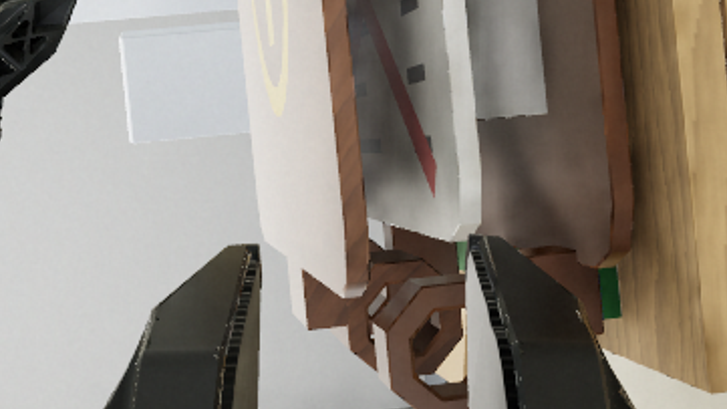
The point at (x=725, y=389) and the green triangular prism near (x=609, y=311) sit about 2.8 centimetres from each other.
The z-distance from the camera to the point at (x=725, y=389) is 15.7 centimetres.
From where the picture was taken, the green triangular prism near (x=609, y=311) is about 18.3 centimetres away.
Of the two, the point at (x=339, y=238) and the point at (x=538, y=131), the farther is the point at (x=538, y=131).
Of the two, the point at (x=369, y=158) and the point at (x=484, y=43), the one nearest the camera is the point at (x=484, y=43).
The image puts the point at (x=639, y=293) at a depth of 17.6 centimetres.
A string stretched from the point at (x=339, y=238) to the point at (x=484, y=43) would measure 3.9 centimetres.
